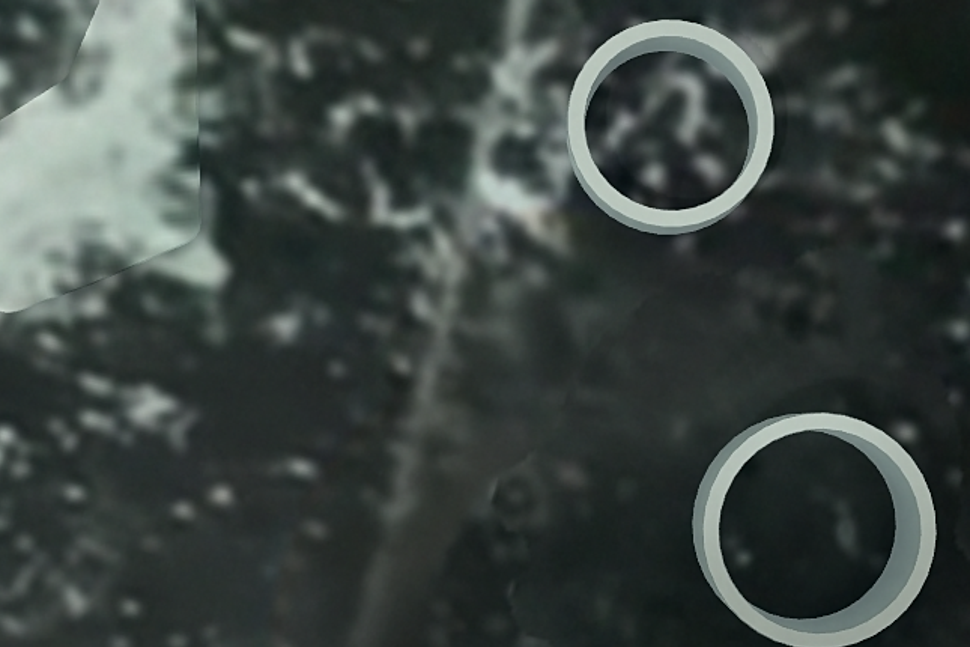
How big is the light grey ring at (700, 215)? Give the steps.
Real size ≈ 1.9 cm
Opposite edges: (670, 19), (670, 234)
Size in pixels = 234 - 19 = 215 px
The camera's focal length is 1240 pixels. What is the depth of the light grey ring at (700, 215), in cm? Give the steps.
Distance from the camera = focal length * real size / size in pixels = 1240 * 1.9 / 215 = 11.0 cm
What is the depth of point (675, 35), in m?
0.11
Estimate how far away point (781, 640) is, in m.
0.11
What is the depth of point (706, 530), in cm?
10.5
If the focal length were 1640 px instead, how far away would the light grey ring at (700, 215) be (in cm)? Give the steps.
Distance from the camera = focal length * real size / size in pixels = 1640 * 1.9 / 215 = 14.5 cm
